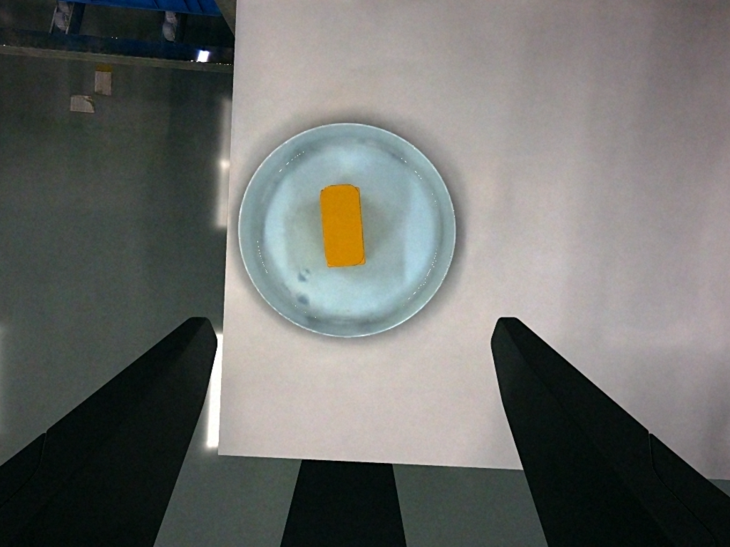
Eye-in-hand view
Between the yellow block @ (338, 246) and pixel (171, 421), the nearer to the camera turns out to be pixel (171, 421).
The depth of pixel (426, 1) is 30.1 cm.
The distance between the lens and pixel (248, 141) is 30.7 cm.
Between pixel (526, 253) and pixel (338, 499), the one lying at greater depth is pixel (338, 499).
Relative to the camera, pixel (542, 60) sits at a depth of 30.8 cm.
The yellow block @ (338, 246) lies at a distance from pixel (171, 421) of about 19.3 cm.
Going straight from pixel (542, 60) to pixel (248, 141) covers 27.3 cm.
